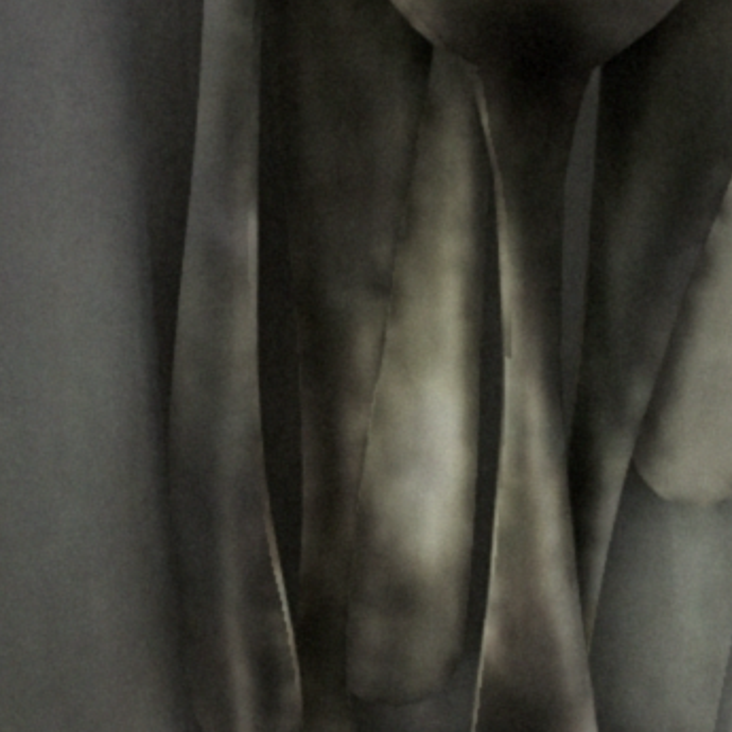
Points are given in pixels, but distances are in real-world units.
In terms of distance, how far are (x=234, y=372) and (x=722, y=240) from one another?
2.10 inches

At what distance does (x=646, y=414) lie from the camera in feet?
0.407

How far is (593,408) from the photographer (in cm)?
12.1

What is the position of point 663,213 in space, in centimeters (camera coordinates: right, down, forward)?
(3.1, -1.6, 10.9)

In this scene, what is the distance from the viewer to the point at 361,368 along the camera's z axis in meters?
0.124

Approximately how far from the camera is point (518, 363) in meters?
0.114

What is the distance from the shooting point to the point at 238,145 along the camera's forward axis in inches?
4.15

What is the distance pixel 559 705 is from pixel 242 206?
73 millimetres

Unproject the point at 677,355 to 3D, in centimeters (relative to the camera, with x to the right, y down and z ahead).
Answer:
(3.6, -0.1, 11.9)

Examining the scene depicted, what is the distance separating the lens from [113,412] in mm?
120

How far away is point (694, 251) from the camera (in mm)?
110

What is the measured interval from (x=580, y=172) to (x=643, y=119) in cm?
1.2

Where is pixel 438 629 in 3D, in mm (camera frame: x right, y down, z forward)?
(9, 34, 136)

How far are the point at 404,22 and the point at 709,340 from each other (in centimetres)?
4.8

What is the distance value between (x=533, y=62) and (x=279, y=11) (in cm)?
3.0

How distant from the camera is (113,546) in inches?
4.88

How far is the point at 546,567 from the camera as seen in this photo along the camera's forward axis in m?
0.124

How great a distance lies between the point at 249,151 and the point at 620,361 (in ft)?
0.151
